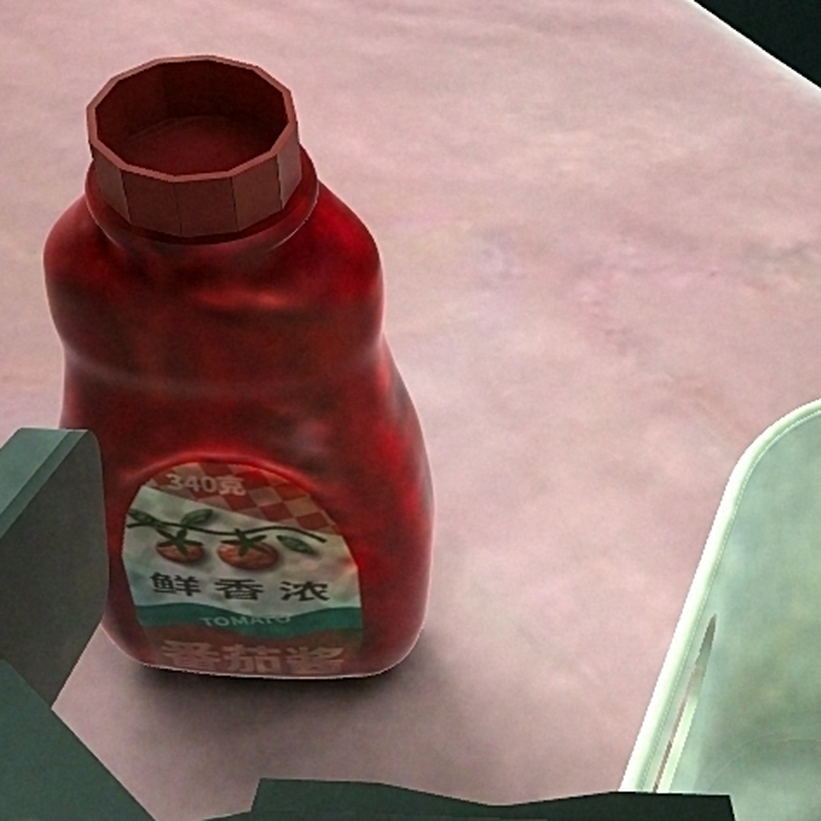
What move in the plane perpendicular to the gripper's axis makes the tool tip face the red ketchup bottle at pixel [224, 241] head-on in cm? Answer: Left 4.6 centimetres and up 1.2 centimetres
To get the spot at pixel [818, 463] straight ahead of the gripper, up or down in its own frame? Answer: Down
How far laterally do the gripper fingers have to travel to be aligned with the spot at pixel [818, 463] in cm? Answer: Right 5.9 centimetres
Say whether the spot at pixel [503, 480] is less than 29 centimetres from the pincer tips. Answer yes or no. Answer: Yes
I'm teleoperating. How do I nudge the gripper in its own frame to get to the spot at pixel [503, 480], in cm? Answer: Left 0.4 centimetres, down 8.8 centimetres and forward 20.8 centimetres
